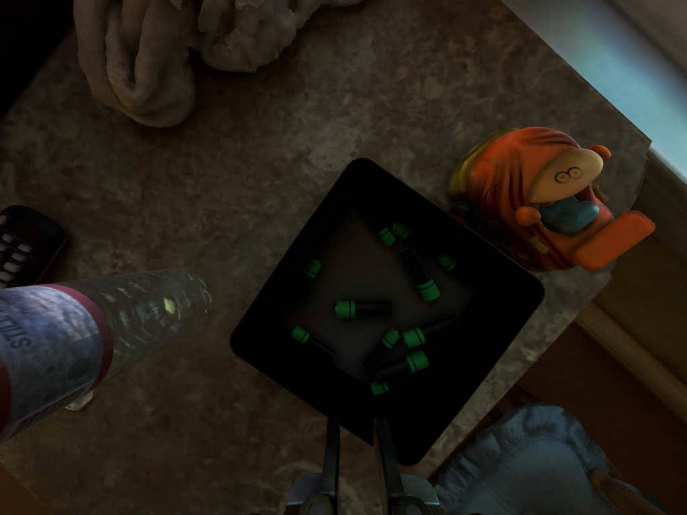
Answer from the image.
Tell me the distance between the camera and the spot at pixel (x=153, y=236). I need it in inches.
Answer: 7.9 inches
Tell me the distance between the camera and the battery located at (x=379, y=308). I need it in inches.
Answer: 7.2 inches
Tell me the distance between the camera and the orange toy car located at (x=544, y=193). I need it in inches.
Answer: 5.4 inches
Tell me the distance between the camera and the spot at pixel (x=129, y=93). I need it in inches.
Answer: 5.8 inches
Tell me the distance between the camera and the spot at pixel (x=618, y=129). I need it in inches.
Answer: 7.8 inches
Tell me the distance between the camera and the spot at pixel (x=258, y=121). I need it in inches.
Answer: 7.7 inches
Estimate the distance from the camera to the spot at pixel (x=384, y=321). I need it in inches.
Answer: 7.8 inches
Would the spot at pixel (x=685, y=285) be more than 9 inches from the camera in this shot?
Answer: Yes
